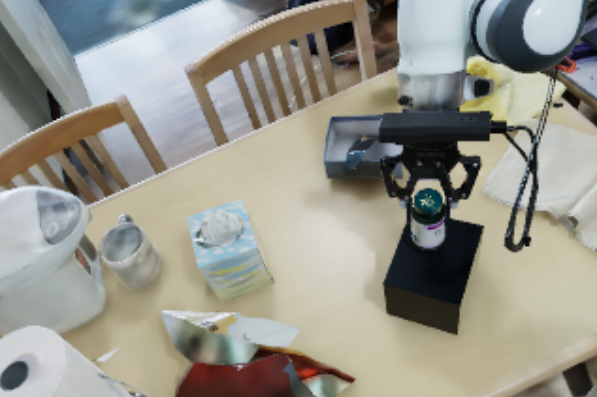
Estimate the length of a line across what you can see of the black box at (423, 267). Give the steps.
Actual span ≈ 12.6 cm
Edge pixels: (391, 258), (472, 281)
Span in pixels = √((472 − 391)² + (281 − 258)²) = 84 px
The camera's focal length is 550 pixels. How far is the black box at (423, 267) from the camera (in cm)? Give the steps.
Depth = focal length × actual span ÷ span in pixels = 550 × 12.6 ÷ 84 = 82.5 cm
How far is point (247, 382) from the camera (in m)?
0.821
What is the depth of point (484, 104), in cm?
114.4
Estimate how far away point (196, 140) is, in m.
2.451
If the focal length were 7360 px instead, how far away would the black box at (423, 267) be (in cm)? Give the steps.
Depth = focal length × actual span ÷ span in pixels = 7360 × 12.6 ÷ 84 = 1104.0 cm
